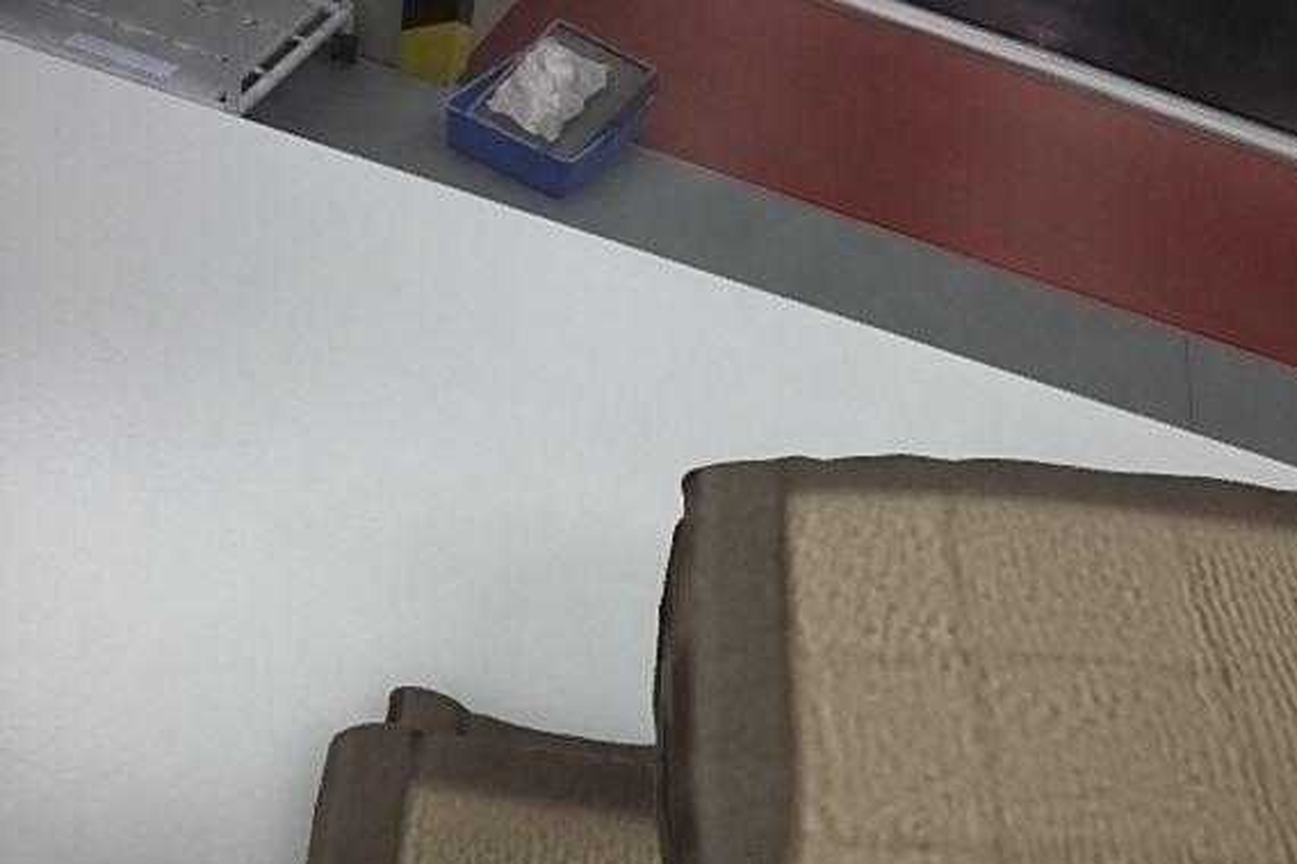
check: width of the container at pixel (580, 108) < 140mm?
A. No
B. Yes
A.
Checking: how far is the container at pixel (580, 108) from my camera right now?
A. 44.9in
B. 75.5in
B.
